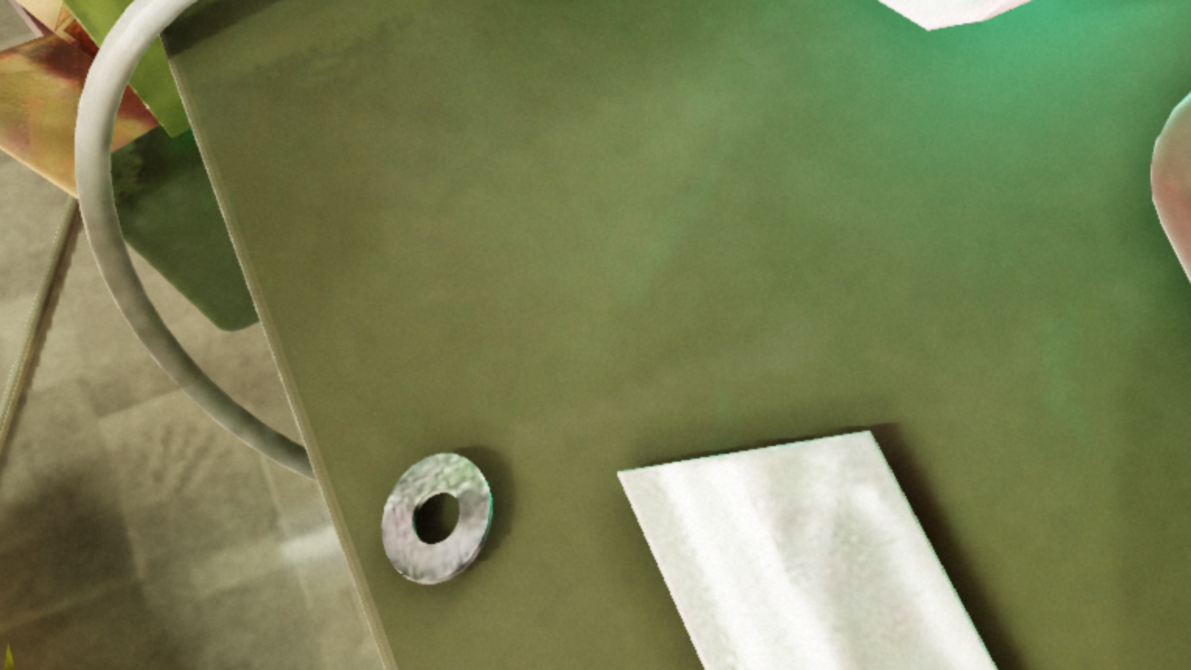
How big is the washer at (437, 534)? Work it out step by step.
True size ≈ 1.5 cm
Opposite edges: (437, 454), (437, 582)
Apparent size = 582 − 454 = 128 px
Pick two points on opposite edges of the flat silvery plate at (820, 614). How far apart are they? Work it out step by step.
True size ≈ 2.9 cm
Opposite edges: (696, 651), (931, 546)
Apparent size = √((931 − 696)² + (651 − 546)²) = 257 px
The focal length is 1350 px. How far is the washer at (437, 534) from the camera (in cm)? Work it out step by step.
Distance from the camera = focal length × true size ÷ apparent size = 1350 × 1.5 ÷ 128 = 15.8 cm
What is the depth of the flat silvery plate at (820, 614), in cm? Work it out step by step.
Distance from the camera = focal length × true size ÷ apparent size = 1350 × 2.9 ÷ 257 = 15.2 cm
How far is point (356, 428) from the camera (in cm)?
16.2
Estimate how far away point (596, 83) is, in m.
0.175
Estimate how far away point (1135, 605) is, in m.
0.153
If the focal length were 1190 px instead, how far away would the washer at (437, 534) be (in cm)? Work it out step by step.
Distance from the camera = focal length × true size ÷ apparent size = 1190 × 1.5 ÷ 128 = 13.9 cm
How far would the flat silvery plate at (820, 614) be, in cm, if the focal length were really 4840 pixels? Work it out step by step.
Distance from the camera = focal length × true size ÷ apparent size = 4840 × 2.9 ÷ 257 = 54.6 cm
